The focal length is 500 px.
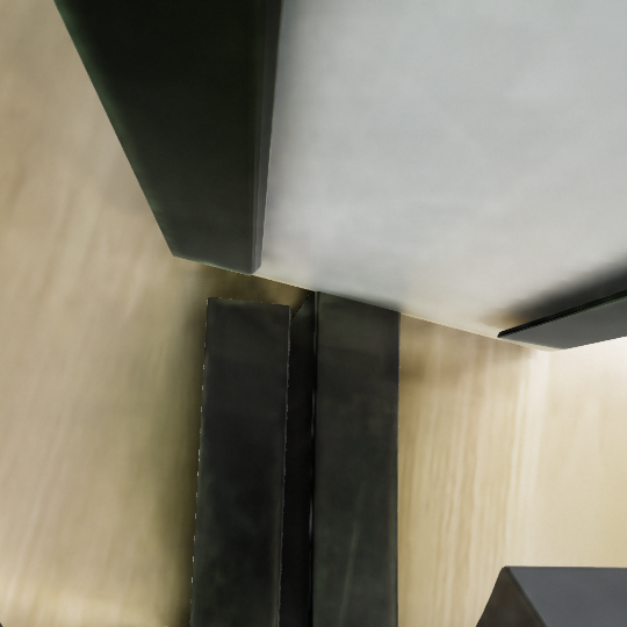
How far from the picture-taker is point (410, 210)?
10.2 cm

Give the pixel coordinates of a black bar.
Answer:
(258, 557)

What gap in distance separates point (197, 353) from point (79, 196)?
0.07 meters

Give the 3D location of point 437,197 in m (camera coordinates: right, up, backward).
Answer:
(0.023, 0.021, -0.095)

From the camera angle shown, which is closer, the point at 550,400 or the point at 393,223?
the point at 393,223

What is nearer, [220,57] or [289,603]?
[220,57]

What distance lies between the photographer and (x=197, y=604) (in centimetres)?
13.8

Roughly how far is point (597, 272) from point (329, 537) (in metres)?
0.11

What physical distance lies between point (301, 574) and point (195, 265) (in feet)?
0.36

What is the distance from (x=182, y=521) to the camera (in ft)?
0.51

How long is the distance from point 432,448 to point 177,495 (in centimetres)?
8.8

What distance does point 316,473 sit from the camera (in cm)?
15.8

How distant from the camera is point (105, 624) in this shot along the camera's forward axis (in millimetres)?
147

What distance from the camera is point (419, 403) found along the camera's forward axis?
0.572 ft

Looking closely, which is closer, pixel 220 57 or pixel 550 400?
pixel 220 57

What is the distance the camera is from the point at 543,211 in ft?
0.30

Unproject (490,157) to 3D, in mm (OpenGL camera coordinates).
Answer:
(27, 24, -80)

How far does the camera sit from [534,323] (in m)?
0.14
